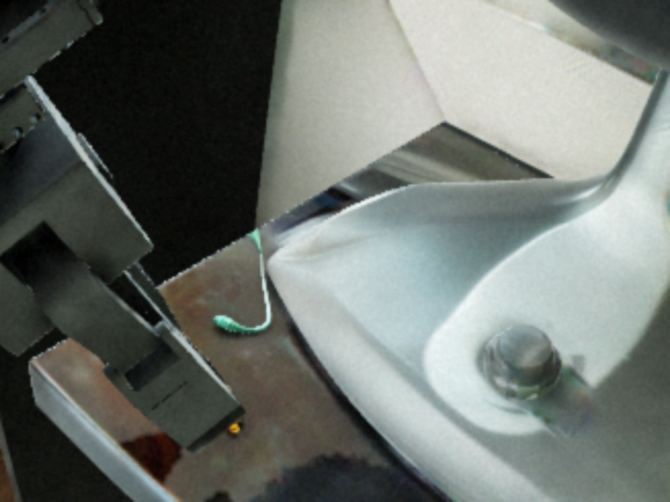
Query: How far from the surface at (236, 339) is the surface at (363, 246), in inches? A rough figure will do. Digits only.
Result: 3
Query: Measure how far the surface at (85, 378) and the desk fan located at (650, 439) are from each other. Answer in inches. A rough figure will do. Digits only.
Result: 11
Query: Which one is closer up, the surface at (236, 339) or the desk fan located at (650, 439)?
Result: desk fan located at (650, 439)
